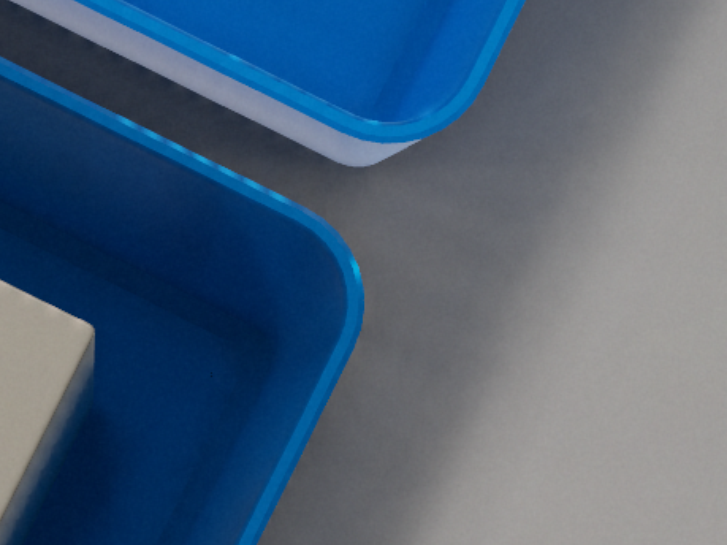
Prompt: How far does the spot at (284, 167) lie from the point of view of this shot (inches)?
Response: Approx. 26.8 inches.

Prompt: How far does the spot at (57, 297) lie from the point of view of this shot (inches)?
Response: Approx. 26.5 inches.

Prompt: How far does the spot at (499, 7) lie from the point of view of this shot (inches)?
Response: Approx. 24.0 inches.

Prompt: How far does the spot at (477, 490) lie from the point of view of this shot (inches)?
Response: Approx. 26.7 inches.

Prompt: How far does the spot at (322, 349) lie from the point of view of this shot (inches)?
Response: Approx. 24.1 inches.

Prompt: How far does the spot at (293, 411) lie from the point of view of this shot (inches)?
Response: Approx. 24.0 inches.

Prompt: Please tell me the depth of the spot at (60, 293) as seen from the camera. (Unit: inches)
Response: Approx. 26.5 inches.

